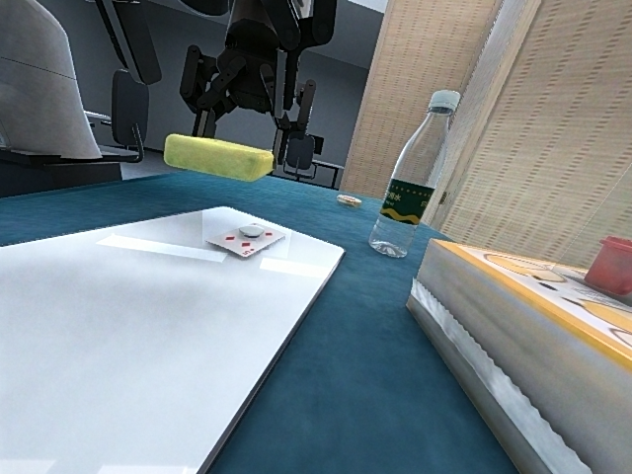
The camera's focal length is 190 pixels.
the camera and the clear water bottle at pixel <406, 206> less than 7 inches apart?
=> no
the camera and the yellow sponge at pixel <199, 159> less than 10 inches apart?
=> yes
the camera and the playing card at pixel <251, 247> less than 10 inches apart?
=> yes
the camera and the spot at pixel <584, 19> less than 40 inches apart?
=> yes
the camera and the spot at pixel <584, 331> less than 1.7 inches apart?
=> no
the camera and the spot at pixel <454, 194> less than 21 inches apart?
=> no
